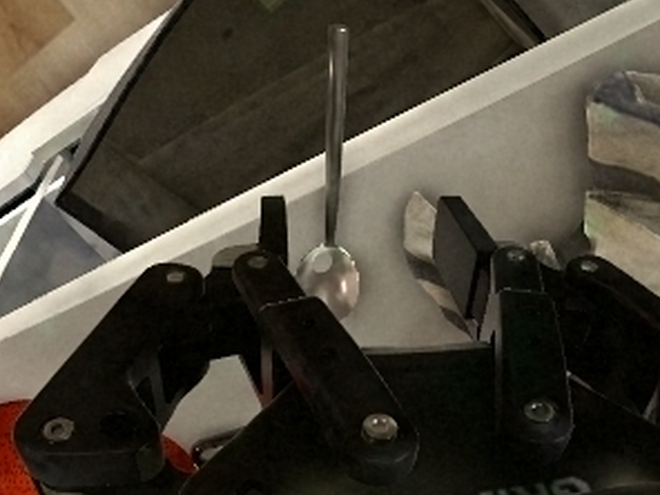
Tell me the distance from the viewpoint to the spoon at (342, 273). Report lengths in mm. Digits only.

285

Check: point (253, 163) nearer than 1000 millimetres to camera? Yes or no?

yes

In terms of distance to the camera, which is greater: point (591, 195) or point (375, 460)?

point (591, 195)

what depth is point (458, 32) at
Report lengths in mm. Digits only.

401

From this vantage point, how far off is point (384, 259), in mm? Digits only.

285

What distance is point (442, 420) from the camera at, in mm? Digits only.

86

